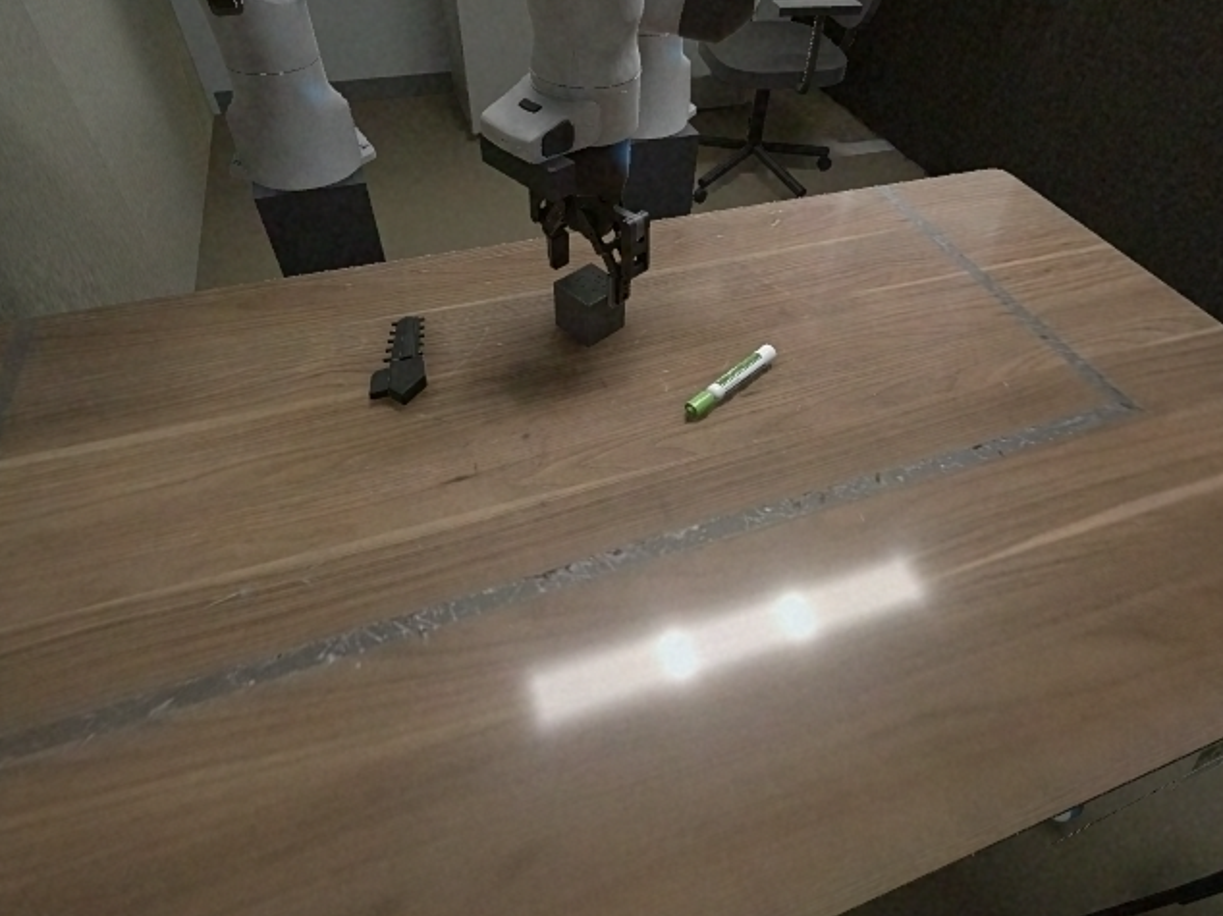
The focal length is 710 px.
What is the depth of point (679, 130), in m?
1.091
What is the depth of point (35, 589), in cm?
52.3
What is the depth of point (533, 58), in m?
0.541
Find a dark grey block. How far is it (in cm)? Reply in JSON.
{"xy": [571, 294], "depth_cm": 70.5}
